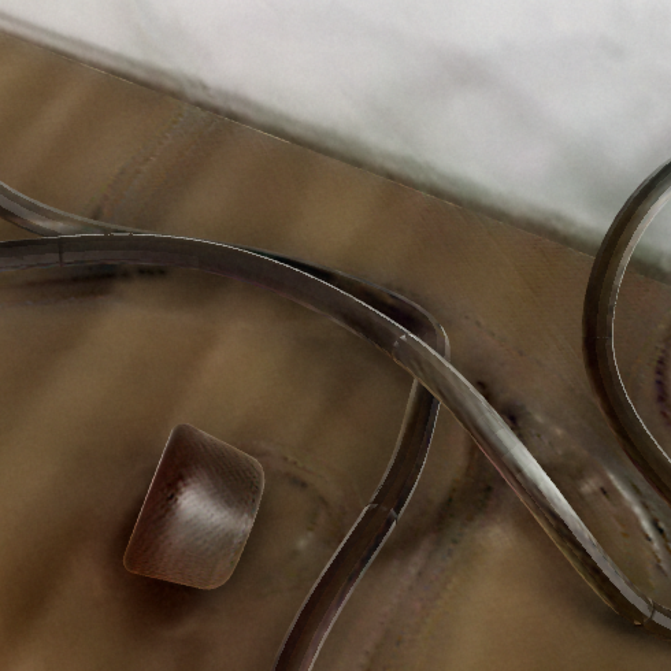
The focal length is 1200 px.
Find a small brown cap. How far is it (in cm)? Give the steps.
Position in the image: (184, 495)
Endpoints: (172, 581), (225, 442)
Span in pixels = √((225 - 172)² + (581 - 442)²) = 149 px
Actual span ≈ 2.3 cm
Depth = focal length · actual span / span in pixels = 1200 · 2.3 / 149 = 18.5 cm
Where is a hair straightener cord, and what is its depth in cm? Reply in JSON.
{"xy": [401, 318], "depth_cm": 23.1}
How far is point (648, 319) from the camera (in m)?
0.256
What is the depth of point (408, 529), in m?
0.214
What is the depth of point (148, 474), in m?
0.212
